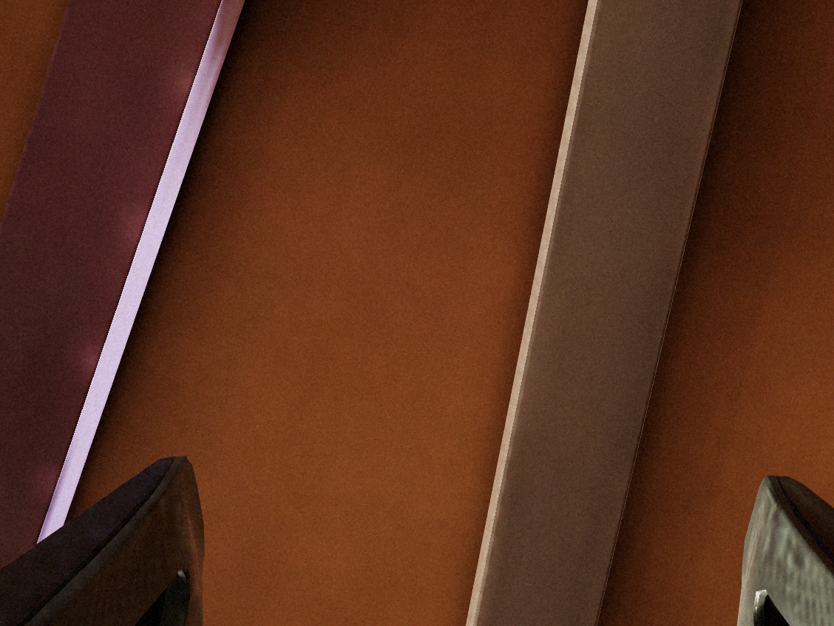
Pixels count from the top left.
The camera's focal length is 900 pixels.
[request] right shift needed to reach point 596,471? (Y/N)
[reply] Y
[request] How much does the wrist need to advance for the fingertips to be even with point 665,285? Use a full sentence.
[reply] Ignoring sideways offset, point 665,285 is ahead of the fingertips along the tool axis by 7.0 cm.
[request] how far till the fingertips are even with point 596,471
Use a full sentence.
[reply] The approach-axis offset between the TCP and point 596,471 is 5.8 cm.
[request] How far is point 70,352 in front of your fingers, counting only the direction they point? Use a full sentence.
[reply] Point 70,352 lies ahead of the gripper tips, along the gripper axis, by 6.6 cm.
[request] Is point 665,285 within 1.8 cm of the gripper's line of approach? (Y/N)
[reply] N
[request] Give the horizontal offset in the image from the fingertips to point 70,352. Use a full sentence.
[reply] Laterally, point 70,352 lies away from the gripper tips by 7.6 cm left.
